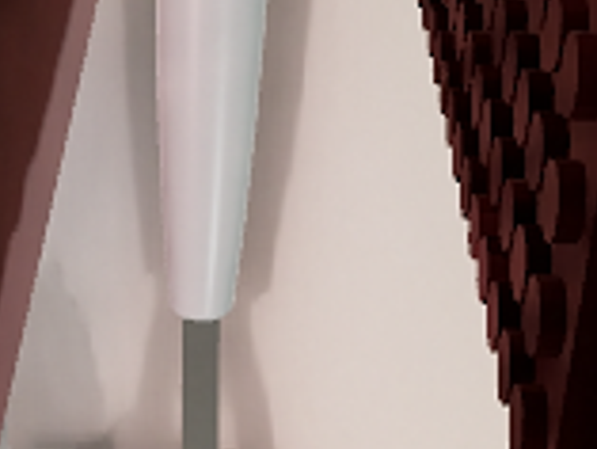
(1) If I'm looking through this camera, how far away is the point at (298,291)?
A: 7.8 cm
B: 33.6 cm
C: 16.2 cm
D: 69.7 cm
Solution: C
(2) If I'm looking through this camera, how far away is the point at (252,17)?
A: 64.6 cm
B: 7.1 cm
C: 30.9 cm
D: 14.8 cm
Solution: D
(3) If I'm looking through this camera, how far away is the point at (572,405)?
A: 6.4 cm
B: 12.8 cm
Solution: A
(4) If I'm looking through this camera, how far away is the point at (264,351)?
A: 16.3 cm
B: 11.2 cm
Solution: A
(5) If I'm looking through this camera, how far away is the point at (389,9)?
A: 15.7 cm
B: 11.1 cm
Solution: A
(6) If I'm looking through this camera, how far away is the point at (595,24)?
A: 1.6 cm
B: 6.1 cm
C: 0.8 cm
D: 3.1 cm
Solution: B
